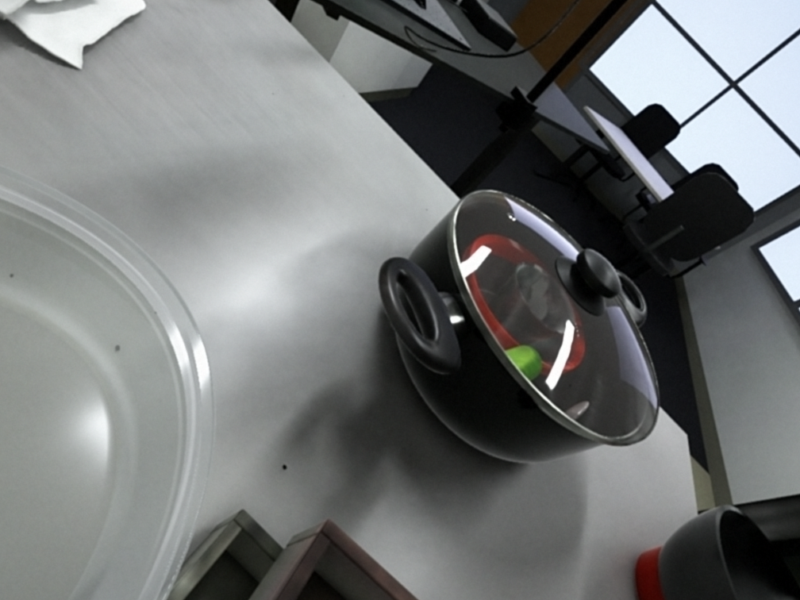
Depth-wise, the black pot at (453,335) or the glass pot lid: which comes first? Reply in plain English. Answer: Looking at the black pot at (453,335) and the glass pot lid, the camera sits closer to the black pot.
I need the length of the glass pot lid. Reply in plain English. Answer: From one end to the other, the glass pot lid is roughly 24.0 centimetres.
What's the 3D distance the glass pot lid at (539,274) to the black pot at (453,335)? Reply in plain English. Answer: Measured in 3D, the distance from the glass pot lid at (539,274) to the black pot at (453,335) is 10.2 centimetres.
